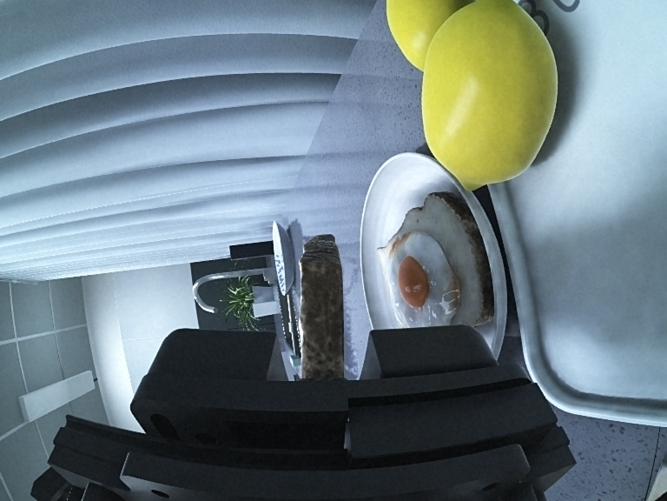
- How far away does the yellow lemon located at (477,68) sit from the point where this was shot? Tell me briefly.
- The yellow lemon located at (477,68) sits about 3.8 inches away.
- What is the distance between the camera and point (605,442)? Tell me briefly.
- Estimated at 3.9 inches.
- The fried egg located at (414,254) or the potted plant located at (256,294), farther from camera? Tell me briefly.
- The potted plant.
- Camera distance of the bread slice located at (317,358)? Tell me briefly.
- It's about 4.9 inches away.
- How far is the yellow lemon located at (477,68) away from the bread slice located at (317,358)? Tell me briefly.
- About 5.0 inches, straight-line.
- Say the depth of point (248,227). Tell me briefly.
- That's 50.7 inches.
